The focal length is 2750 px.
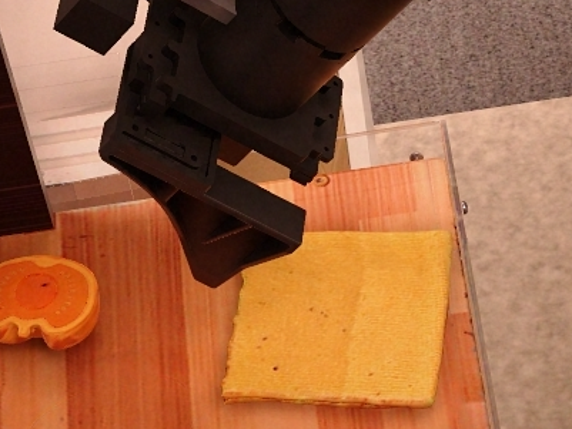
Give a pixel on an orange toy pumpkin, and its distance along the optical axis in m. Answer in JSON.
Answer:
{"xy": [46, 295], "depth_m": 1.354}

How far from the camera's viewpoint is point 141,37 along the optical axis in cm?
120.1

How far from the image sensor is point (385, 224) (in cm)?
138.9

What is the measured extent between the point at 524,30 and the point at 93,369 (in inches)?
37.05

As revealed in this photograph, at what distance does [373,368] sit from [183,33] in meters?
0.212

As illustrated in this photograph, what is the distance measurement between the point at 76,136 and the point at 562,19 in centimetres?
86.6

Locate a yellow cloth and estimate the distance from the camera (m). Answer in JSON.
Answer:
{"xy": [380, 285], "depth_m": 1.352}

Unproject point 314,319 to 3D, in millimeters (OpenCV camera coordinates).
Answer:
(14, 52, 1343)

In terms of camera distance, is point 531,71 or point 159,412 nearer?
point 159,412

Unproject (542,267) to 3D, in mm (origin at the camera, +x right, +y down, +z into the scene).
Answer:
(191, 39, 2049)

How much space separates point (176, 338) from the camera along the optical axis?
1.357 metres

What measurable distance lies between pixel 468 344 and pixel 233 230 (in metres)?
0.168

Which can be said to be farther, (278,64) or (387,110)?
(387,110)

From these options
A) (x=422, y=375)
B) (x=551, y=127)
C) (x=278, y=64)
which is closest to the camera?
(x=278, y=64)

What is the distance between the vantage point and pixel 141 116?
1.187 meters

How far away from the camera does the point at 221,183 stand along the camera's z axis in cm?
120.0

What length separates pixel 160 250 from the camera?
1397 millimetres

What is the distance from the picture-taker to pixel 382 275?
53.37 inches

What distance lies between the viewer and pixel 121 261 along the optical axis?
1.395m
